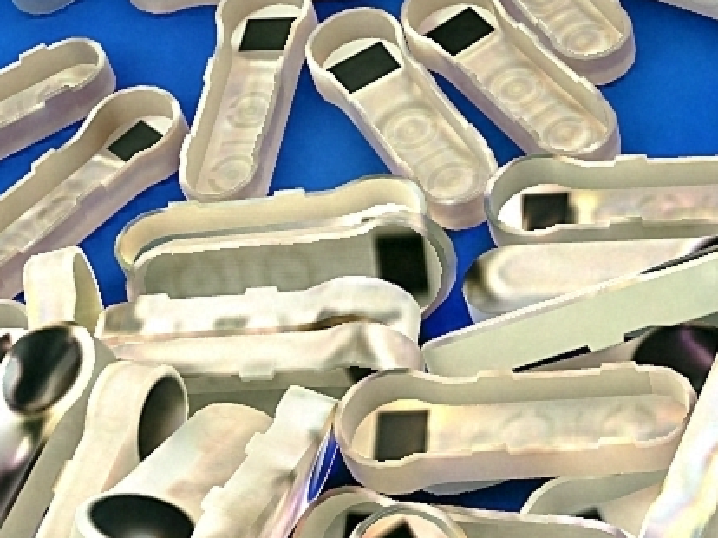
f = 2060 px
the spot at (417,514) camera range:
29.4 centimeters
d(the spot at (25,195), the spot at (61,384)):
6.7 centimeters
the spot at (61,384)-the spot at (156,40) closer to camera:
the spot at (61,384)
the spot at (191,68) z distance from camera:
39.6 centimeters
the spot at (25,195) distance from lens:
37.7 centimeters
estimated depth of the spot at (696,233):
33.5 centimeters
